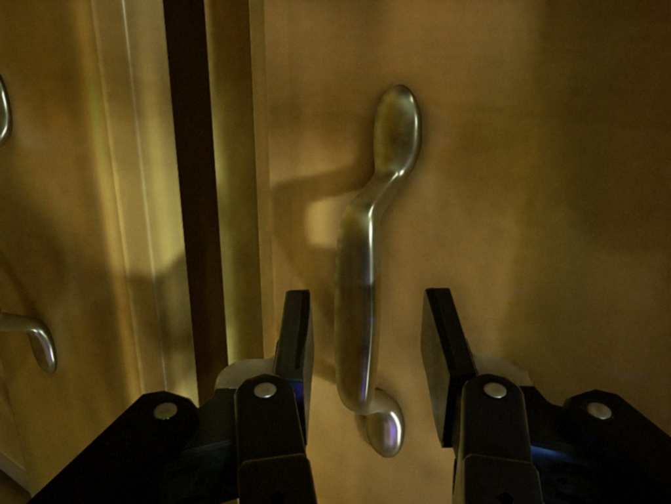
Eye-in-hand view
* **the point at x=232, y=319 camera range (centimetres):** 28.3
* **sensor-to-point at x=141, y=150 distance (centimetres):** 19.4
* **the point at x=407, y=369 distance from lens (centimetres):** 20.4
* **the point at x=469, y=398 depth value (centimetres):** 11.8
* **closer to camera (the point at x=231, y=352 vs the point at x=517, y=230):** point at x=517, y=230
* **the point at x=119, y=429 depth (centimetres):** 11.1
